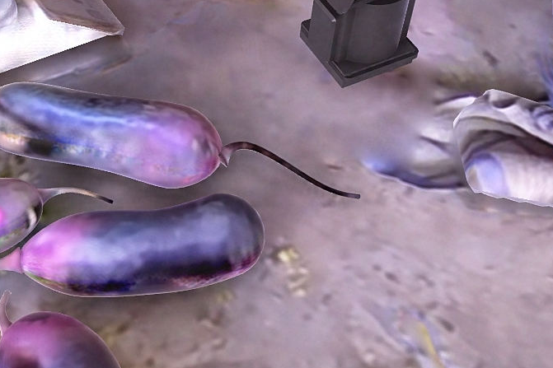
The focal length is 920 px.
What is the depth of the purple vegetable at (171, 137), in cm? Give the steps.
Physical span ≈ 6.4 cm
Edges: (161, 186), (179, 103)
Span in the image = sqrt((179 - 161)^2 + (186 - 103)^2) = 85 px
Depth = focal length * physical span / span in the image = 920 * 6.4 / 85 = 69.3 cm
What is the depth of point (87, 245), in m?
0.596
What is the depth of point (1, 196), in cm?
61.8
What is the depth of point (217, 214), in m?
0.617
